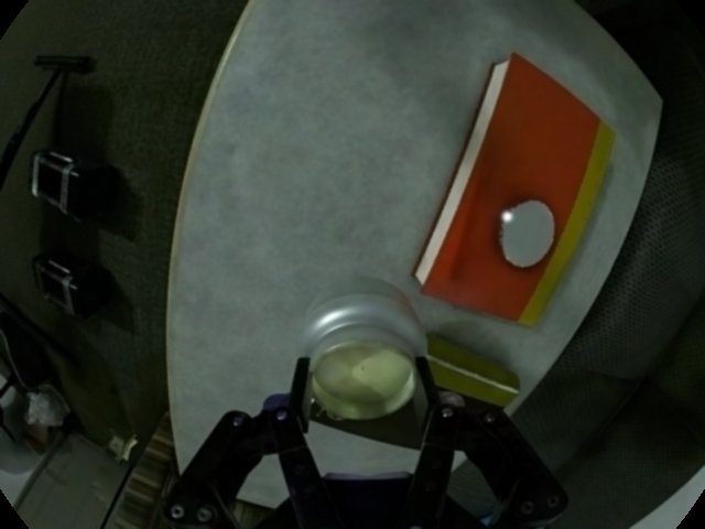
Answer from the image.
1. Farther one, the candle jar near (366, 323) or the red book near (520, 150)?
The red book.
2. is the candle jar near (366, 323) thinner than 30 mm across
Yes or no?
No.
3. what is distance of the silver candle lid to the camera
218 mm.
